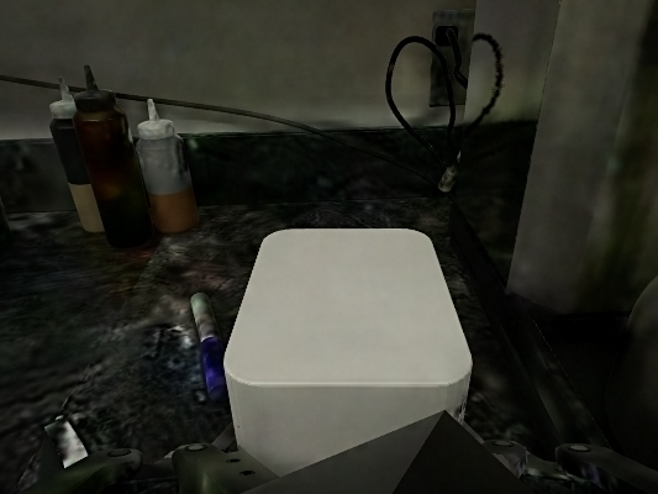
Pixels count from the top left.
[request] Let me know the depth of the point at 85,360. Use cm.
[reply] Roughly 40.9 centimeters.
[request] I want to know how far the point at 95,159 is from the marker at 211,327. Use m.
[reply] 0.249 meters or so.
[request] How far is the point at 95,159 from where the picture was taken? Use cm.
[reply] Close to 51.8 centimeters.
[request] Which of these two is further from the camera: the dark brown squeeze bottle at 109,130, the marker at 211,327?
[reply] I think the dark brown squeeze bottle.
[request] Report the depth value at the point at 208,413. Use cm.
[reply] Its depth is about 35.3 centimeters.
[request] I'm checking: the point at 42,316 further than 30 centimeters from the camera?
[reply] yes
